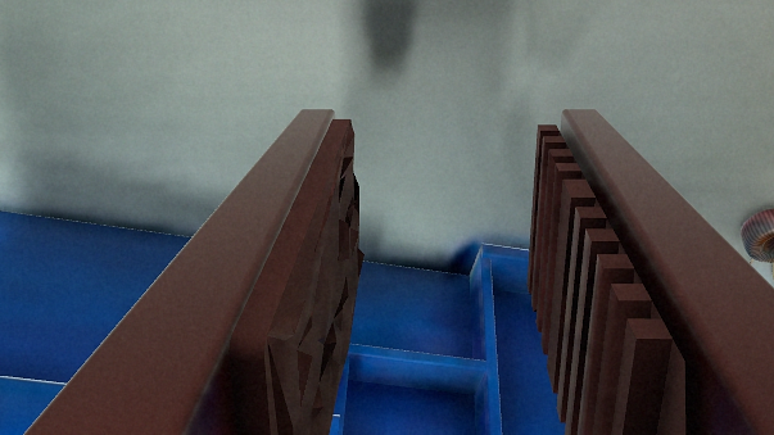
The move that takes the tool tip to the coil @ [768, 240], in its own frame, is 72 millimetres to the right, 36 millimetres down and 64 millimetres forward.
Before approaching point [401, 343], the arm must first move 8 millimetres to the left and 54 millimetres down.
The distance separating point [7, 153] from the fingertips is 110 millimetres.
Along the gripper's pointing direction, point [401, 343] lies ahead of the fingertips by 49 millimetres.
